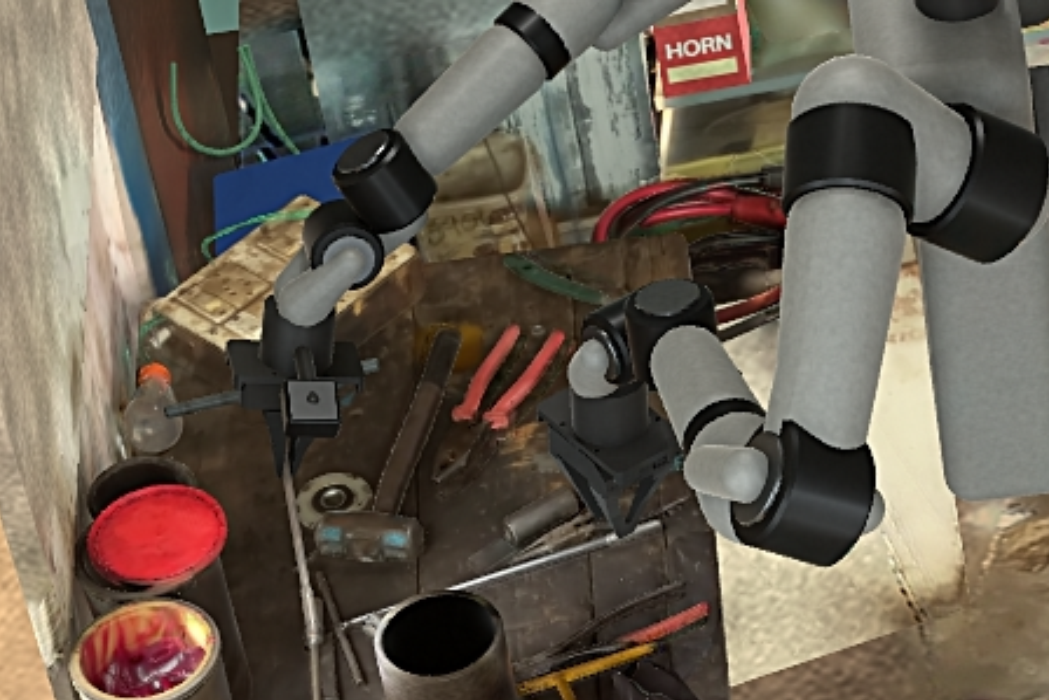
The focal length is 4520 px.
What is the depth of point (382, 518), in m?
3.55
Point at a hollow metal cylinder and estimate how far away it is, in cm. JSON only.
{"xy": [422, 652], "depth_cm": 334.7}
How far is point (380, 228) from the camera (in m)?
3.44
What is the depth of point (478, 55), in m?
3.45
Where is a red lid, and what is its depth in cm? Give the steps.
Position in the image: (151, 532)
Opposite edges: (90, 559), (224, 514)
Span in pixels = √((224 − 90)² + (559 − 514)²) = 141 px
Actual span ≈ 10.5 cm
Distance = focal length × actual span ÷ span in pixels = 4520 × 10.5 ÷ 141 = 336.6 cm
